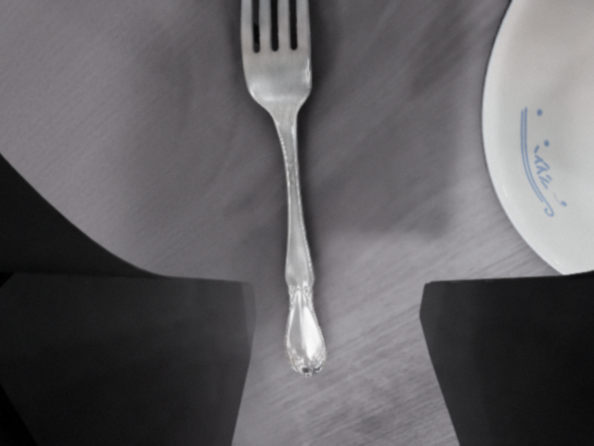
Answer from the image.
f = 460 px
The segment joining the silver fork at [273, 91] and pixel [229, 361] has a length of 103 millimeters.
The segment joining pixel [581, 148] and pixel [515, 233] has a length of 53 millimeters.
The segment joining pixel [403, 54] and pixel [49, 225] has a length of 152 millimeters.
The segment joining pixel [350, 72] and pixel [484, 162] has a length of 59 millimeters.
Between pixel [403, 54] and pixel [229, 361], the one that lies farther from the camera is pixel [403, 54].
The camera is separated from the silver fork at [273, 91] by 160 millimeters.
